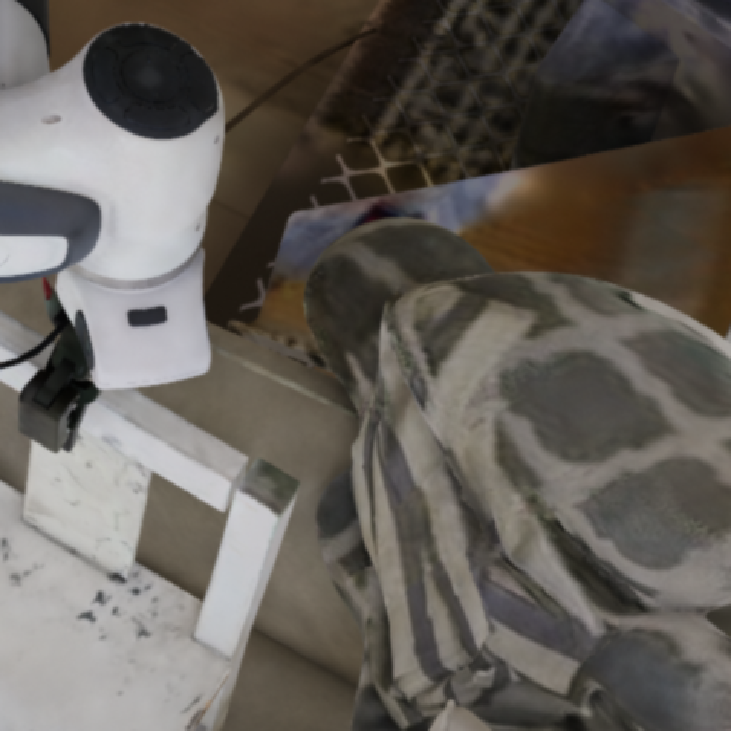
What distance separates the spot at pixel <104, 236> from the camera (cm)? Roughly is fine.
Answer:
around 142 cm
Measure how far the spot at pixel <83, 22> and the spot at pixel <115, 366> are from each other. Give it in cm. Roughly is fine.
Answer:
around 149 cm
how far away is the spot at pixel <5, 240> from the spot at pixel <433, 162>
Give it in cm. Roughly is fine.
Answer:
around 149 cm
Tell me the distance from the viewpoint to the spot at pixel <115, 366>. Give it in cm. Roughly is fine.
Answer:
around 146 cm
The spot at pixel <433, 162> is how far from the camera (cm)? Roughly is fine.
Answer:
around 283 cm
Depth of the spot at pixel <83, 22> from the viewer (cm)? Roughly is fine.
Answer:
around 289 cm
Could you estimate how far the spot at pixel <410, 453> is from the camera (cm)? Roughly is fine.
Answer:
around 189 cm
